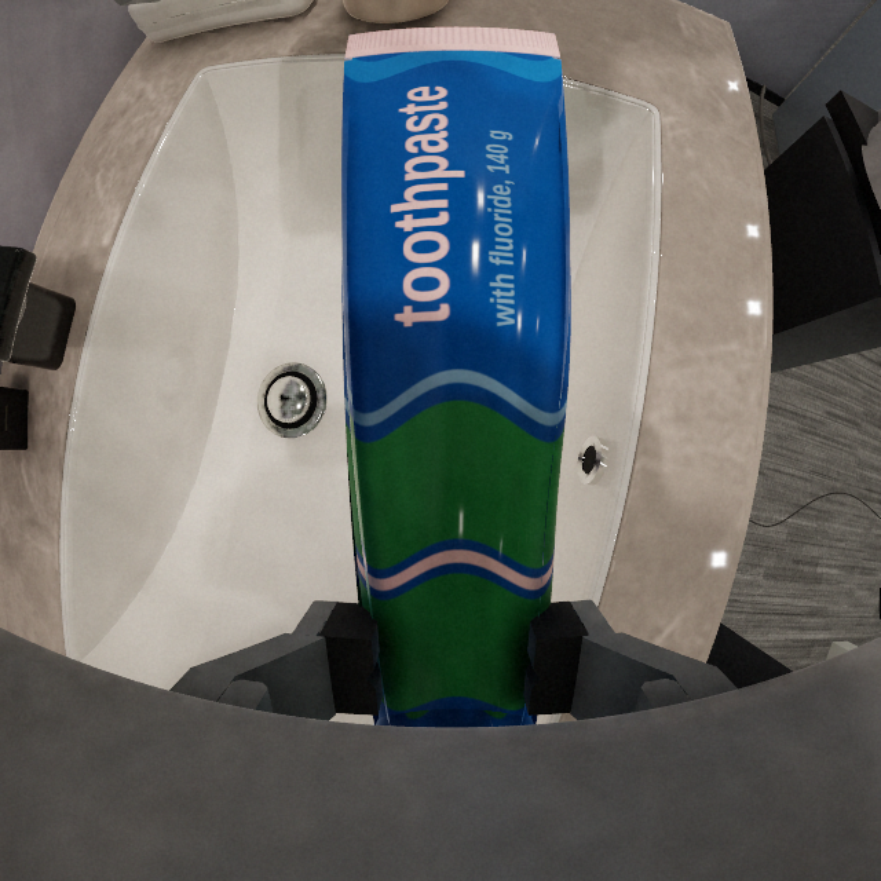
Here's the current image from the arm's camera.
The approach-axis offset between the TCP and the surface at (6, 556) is 0.105 meters.
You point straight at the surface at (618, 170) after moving 0.111 meters right and 0.204 meters up.
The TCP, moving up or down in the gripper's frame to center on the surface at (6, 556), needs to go 0.056 meters down.
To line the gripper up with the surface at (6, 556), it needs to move 0.328 meters left.
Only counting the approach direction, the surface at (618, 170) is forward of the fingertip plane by 0.170 meters.
